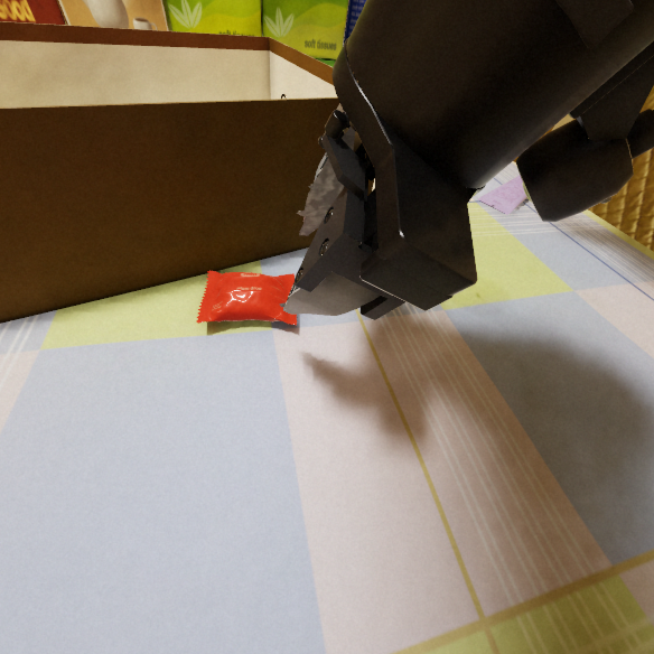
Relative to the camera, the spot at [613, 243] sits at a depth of 355 millimeters.
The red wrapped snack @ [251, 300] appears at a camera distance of 196 millimeters.
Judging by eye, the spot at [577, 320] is 258 millimeters from the camera.
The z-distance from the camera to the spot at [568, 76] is 65 millimeters.
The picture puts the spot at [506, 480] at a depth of 166 millimeters.
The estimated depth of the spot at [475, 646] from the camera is 123 millimeters.
